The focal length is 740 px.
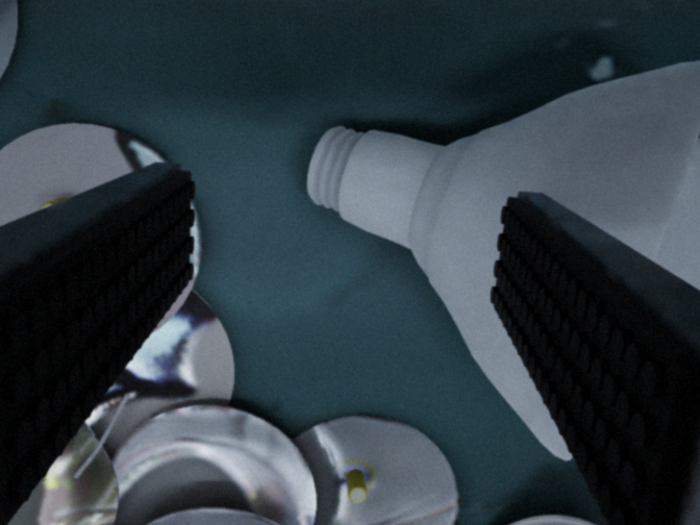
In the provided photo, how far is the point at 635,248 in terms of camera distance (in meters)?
0.161

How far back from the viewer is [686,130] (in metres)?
0.166

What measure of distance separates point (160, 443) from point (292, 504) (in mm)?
54

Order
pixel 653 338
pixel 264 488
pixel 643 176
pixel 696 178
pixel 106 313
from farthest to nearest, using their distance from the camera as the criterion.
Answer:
1. pixel 264 488
2. pixel 696 178
3. pixel 643 176
4. pixel 106 313
5. pixel 653 338

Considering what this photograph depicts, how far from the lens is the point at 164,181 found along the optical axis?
0.116 metres

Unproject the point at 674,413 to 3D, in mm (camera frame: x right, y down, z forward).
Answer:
(26, 12, 60)

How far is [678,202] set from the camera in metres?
0.234

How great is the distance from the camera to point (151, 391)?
271mm

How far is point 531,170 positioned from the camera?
186mm

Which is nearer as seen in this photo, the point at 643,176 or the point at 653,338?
the point at 653,338

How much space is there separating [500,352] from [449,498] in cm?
11.5

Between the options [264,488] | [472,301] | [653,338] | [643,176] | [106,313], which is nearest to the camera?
[653,338]

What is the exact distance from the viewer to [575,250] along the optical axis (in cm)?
9.3

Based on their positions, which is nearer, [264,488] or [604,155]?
[604,155]

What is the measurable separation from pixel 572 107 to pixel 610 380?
0.137m

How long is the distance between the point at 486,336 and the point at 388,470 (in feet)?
0.350

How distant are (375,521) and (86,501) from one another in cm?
10.7

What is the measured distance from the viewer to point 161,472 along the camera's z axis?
10.80 inches

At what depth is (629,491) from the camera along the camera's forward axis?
0.211ft

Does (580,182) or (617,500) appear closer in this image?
(617,500)

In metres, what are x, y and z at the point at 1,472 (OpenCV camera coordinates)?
(-0.029, 0.018, 0.063)

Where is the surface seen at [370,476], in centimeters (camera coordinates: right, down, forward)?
(0.8, 8.2, 28.3)
